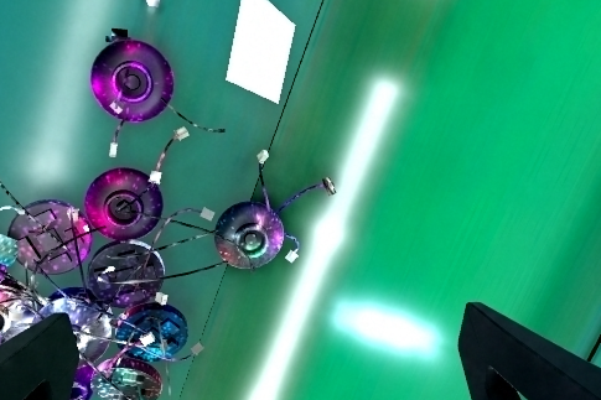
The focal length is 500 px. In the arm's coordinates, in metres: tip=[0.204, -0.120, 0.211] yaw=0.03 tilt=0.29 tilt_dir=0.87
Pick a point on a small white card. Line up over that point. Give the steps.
Small white card: pixel (254, 55)
Spot straight below the gripper: (206, 164)
Gap right in the picture ≈ 0.030 m
Gap up in the picture ≈ 0.061 m
Picture right, in the arm's axes = (cos(yaw), sin(yaw)) = (cos(0.03), sin(0.03)) = (1.000, 0.030)
Picture up, in the arm's axes = (-sin(yaw), cos(yaw)) = (-0.030, 1.000)
Move = gap right × picture right + gap up × picture up = 0.030 × (1.000, 0.030) + 0.061 × (-0.030, 1.000) = (0.028, 0.062) m
Goal = tip + move = (0.204, -0.120) + (0.028, 0.062) = (0.232, -0.058) m
Distance to move = √(0.028² + 0.062²) = 0.068 m
Lined up before the move (within 0.02 m)? 0.068 ≥ 0.02, so no
